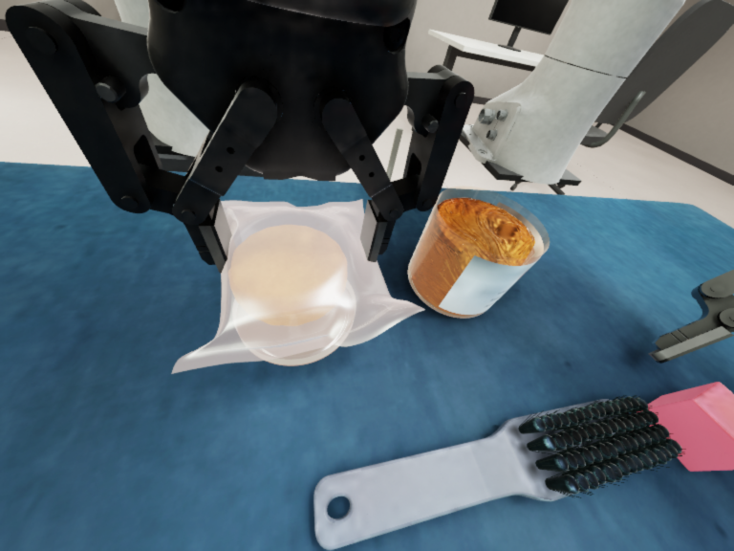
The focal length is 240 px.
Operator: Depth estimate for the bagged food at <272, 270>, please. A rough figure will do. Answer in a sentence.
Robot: The depth is 13 cm.
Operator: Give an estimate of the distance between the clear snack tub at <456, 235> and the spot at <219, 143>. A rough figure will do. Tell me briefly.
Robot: ~13 cm
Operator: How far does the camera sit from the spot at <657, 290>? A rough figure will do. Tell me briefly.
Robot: Somewhere near 27 cm.
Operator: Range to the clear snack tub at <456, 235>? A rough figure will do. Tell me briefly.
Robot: 15 cm or so.
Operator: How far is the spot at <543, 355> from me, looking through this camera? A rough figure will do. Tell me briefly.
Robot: Estimated at 19 cm.
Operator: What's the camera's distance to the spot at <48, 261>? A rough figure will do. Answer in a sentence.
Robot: It's 18 cm away.
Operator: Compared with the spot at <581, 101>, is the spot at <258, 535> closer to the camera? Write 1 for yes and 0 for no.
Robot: 1
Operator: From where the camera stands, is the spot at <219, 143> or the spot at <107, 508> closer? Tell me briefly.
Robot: The spot at <219, 143>, by the look of it.
